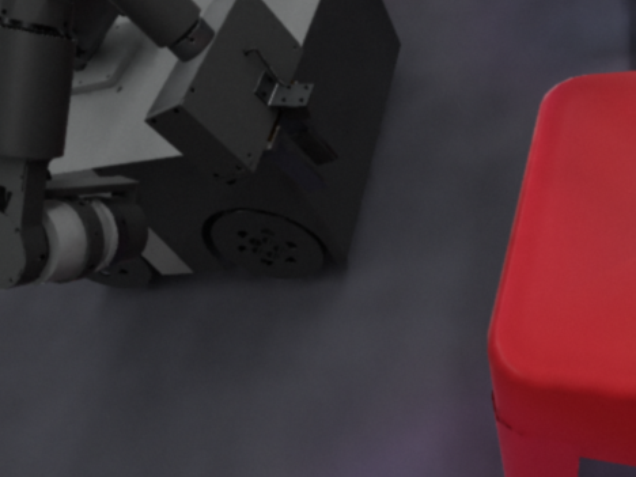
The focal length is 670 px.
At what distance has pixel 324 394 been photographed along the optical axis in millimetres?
979

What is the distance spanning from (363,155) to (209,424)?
48.4 cm

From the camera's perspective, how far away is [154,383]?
3.724ft

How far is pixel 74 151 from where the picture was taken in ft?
3.405

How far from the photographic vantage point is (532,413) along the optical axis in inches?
14.61

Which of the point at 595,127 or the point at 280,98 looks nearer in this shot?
the point at 595,127

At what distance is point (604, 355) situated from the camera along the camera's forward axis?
34.1 cm

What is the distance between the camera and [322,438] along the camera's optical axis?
93.8 centimetres

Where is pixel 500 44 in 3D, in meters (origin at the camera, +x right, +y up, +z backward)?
(0.363, 0.386, -1.285)

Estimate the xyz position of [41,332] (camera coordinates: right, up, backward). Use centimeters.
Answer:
(-51.6, -17.4, -134.0)

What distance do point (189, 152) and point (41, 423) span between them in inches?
32.38

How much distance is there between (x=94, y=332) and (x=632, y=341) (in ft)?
3.607

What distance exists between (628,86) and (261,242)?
69.8 centimetres

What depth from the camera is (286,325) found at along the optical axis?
1.088 metres

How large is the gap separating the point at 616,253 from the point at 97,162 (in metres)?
0.793

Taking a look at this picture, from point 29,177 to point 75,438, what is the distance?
2.361ft

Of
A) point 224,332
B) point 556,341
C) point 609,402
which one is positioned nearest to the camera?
point 609,402

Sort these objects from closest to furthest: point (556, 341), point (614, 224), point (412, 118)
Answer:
point (556, 341), point (614, 224), point (412, 118)

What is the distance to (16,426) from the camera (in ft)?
3.979

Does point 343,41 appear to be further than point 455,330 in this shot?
Yes

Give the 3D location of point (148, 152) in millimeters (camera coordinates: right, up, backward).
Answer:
(-230, 119, -949)

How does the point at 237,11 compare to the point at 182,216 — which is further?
the point at 182,216

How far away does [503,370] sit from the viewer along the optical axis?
0.364 metres
